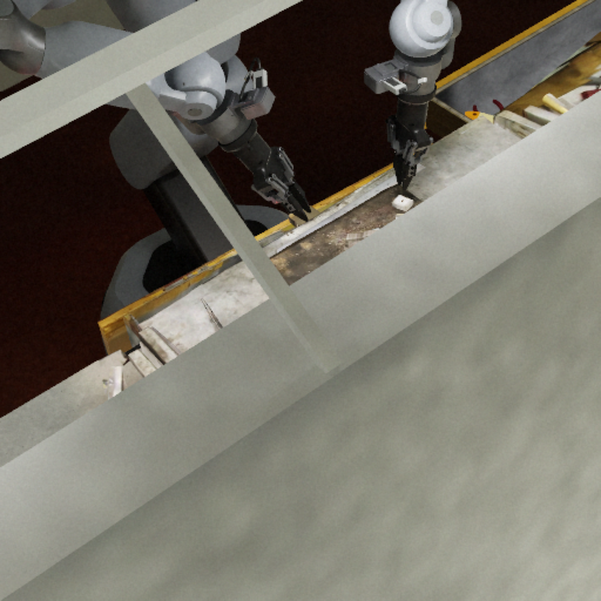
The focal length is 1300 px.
<question>What margin of depth does point (576, 32) have over point (287, 243), in m?</question>
<answer>Taking point (287, 243) as the reference, point (576, 32) is farther away by 0.70 meters.</answer>
<question>Next: point (262, 78) or point (180, 291), which is closer to the camera?</question>
<answer>Weighing point (262, 78) against point (180, 291) for camera distance, the nearer is point (262, 78).</answer>
<question>Point (270, 164) — depth, in m?</question>
<answer>The camera is separated from point (270, 164) by 2.07 meters.</answer>
<question>Please report the distance between the lens and point (390, 117). Measure in m.</question>
<answer>Point (390, 117) is at a depth of 2.15 meters.</answer>
<question>So how far away from us is point (443, 127) in this picture, in m?</question>
<answer>By my estimate, point (443, 127) is 2.73 meters from the camera.</answer>
<question>need distance point (287, 243) to point (180, 291)
Measure in m.</question>
<answer>The actual distance between point (287, 243) and point (180, 291) is close to 0.28 meters.</answer>
